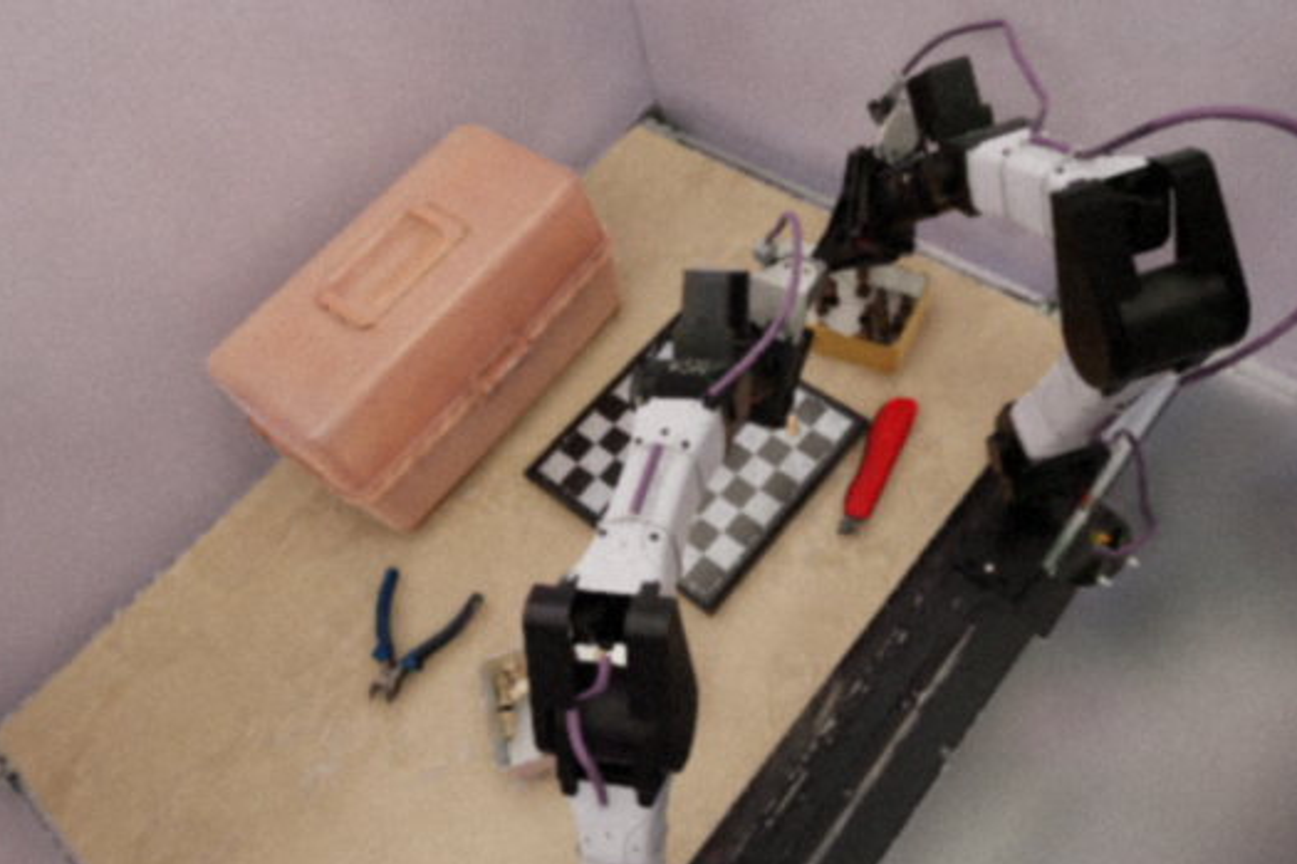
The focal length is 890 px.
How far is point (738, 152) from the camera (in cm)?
126.8
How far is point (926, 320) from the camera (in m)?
1.06
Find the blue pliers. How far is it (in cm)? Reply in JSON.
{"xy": [389, 677], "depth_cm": 93.5}
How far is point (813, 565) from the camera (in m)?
0.94
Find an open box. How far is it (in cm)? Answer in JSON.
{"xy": [513, 761], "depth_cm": 88.5}
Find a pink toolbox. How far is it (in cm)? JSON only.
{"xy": [441, 263], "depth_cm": 92.0}
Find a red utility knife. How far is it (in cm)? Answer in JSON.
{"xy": [860, 501], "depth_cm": 95.1}
